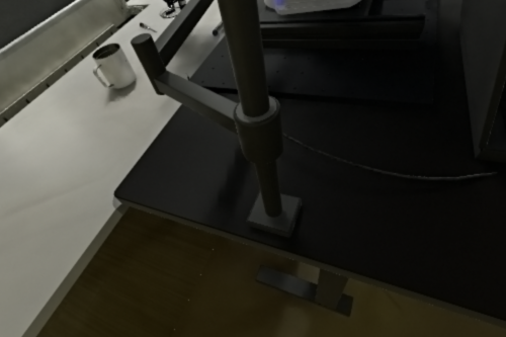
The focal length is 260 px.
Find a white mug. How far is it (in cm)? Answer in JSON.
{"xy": [110, 57], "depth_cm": 71.9}
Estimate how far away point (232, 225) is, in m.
0.357
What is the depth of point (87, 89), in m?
0.831
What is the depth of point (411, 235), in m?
0.303
